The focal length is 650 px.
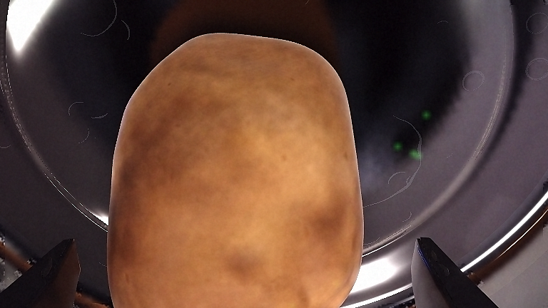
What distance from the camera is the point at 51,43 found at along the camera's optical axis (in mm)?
162

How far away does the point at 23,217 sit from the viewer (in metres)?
0.196

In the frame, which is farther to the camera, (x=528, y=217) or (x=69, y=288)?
(x=528, y=217)

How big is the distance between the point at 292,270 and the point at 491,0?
8.3 centimetres

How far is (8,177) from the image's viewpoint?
0.188 m

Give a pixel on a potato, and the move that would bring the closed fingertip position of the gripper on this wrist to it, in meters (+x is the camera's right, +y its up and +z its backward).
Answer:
(235, 162), offset (-0.001, 0.023, 0.031)

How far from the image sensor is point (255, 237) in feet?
0.413

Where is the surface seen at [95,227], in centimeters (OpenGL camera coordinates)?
(-5.5, -2.3, -19.9)

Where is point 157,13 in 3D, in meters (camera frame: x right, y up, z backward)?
(-0.028, 0.034, -0.157)

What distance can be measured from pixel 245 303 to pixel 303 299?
0.041ft

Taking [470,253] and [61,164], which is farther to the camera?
[470,253]

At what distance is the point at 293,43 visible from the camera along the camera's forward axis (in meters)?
0.142

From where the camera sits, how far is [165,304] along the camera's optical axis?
0.437ft

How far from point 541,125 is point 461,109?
2.4 cm

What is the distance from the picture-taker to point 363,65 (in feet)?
0.540

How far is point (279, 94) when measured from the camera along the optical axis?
12.4cm

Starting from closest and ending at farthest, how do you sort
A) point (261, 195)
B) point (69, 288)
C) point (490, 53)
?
point (261, 195) < point (69, 288) < point (490, 53)

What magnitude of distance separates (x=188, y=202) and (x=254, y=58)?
0.034 meters
